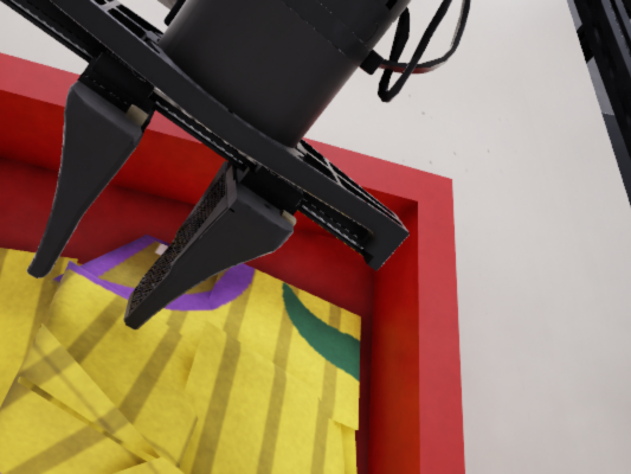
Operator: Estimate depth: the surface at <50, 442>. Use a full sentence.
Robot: The surface at <50, 442> sits 19.9 centimetres from the camera.
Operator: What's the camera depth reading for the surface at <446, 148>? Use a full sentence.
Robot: By my estimate, the surface at <446, 148> is 45.5 centimetres from the camera.
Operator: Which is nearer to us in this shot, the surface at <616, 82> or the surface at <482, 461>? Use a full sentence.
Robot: Comparing how far the surface at <616, 82> and the surface at <482, 461> are from the camera, the nearer is the surface at <482, 461>.
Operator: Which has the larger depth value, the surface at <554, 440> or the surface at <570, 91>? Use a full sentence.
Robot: When the surface at <554, 440> and the surface at <570, 91> are compared by camera distance, the farther is the surface at <570, 91>.
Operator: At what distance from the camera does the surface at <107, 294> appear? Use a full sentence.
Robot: By my estimate, the surface at <107, 294> is 25.7 centimetres from the camera.
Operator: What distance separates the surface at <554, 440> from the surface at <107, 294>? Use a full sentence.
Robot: The surface at <107, 294> lies at a distance from the surface at <554, 440> of about 27.0 centimetres.
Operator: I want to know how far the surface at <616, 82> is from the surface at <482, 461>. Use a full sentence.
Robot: The straight-line distance between the surface at <616, 82> and the surface at <482, 461> is 43.9 centimetres.
